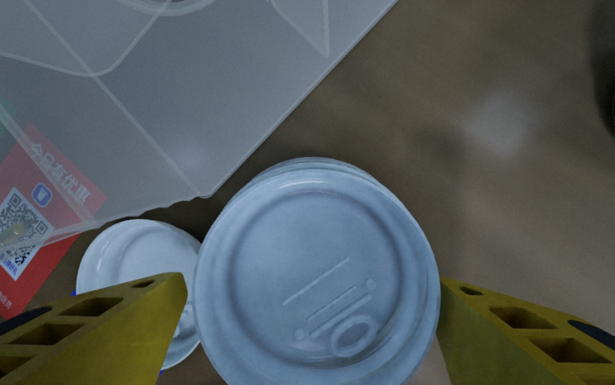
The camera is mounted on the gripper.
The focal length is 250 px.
Query: To aim at the spot at pixel (293, 156), where should the TCP go, across and up or down? Tell me briefly.
Result: Move 0.8 cm to the left and 3.0 cm up.
Query: How far back from the lens is the spot at pixel (411, 67)? Tell me briefly.
Result: Roughly 13.1 cm.
Query: how do i move the hand so it points straight at the spot at pixel (336, 204), left/right and up/down
Tell me briefly.
Result: Roughly 1.3 cm to the right and 2.5 cm up.
